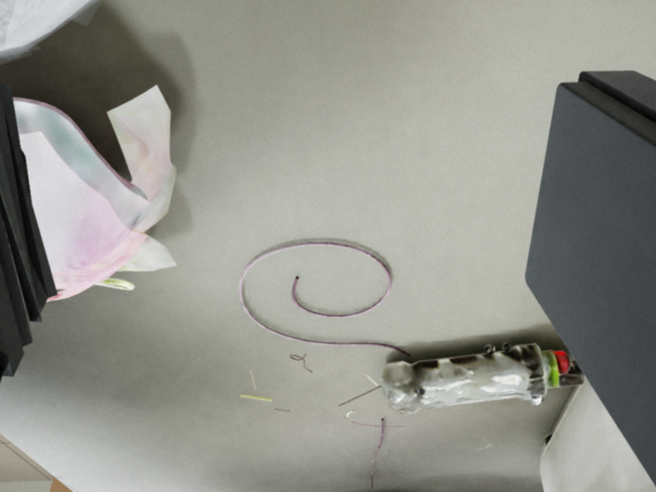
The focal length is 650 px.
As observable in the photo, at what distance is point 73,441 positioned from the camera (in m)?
0.383

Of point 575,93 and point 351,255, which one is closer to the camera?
point 575,93

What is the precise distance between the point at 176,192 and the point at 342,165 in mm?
56

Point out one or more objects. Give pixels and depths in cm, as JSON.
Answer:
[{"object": "silver cylinder", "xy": [508, 373], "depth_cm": 28.1}]

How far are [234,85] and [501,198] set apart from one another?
9.6 cm

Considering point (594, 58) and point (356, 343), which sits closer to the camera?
point (594, 58)

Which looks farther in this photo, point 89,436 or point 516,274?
point 89,436

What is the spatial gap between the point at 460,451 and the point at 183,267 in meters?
0.230

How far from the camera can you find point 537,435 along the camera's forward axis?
373 mm

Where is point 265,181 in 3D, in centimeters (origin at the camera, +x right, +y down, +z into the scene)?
(-2.0, -2.1, 21.1)

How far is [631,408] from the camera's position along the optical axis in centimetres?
6.1

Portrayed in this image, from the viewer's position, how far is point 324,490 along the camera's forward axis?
452 mm

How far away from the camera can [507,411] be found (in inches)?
13.71

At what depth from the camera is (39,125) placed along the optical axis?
158 mm

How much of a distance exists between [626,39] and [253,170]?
0.112 m

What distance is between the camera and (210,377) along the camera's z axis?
1.045 ft

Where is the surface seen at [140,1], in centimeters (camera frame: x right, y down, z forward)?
(-4.7, -6.1, 16.1)

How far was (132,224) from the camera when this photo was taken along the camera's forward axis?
0.600ft
